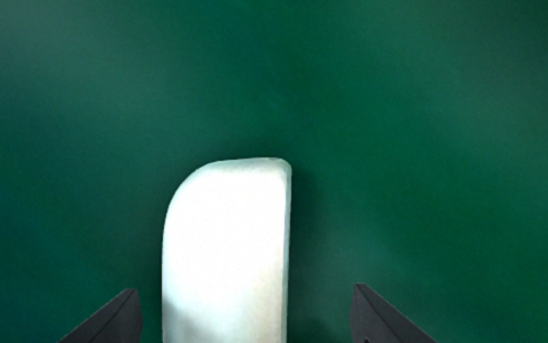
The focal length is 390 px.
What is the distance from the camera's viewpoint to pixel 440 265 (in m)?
0.14

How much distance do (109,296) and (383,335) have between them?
0.10 meters

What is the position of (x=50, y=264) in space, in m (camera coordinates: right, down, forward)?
(-0.078, 0.033, 0.134)

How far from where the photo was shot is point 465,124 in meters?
0.14

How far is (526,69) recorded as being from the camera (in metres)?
0.14

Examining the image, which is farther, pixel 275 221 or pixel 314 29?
pixel 314 29

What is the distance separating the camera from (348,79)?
13.2cm

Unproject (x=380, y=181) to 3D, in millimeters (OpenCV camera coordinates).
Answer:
(36, 4, 137)

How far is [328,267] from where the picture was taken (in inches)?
5.52

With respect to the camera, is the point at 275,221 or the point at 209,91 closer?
the point at 275,221

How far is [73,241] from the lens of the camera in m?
0.13

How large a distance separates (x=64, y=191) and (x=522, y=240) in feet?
0.53

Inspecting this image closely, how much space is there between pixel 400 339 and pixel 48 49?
0.13 metres

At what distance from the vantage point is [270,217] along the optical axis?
100 mm

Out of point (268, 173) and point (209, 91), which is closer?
point (268, 173)

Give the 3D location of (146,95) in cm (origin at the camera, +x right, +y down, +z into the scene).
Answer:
(-4.2, -2.5, 12.8)

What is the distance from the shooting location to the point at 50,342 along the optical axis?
138 millimetres

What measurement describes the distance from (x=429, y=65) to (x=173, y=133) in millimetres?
87

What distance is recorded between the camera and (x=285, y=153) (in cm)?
13.4

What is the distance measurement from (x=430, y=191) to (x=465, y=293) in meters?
0.04
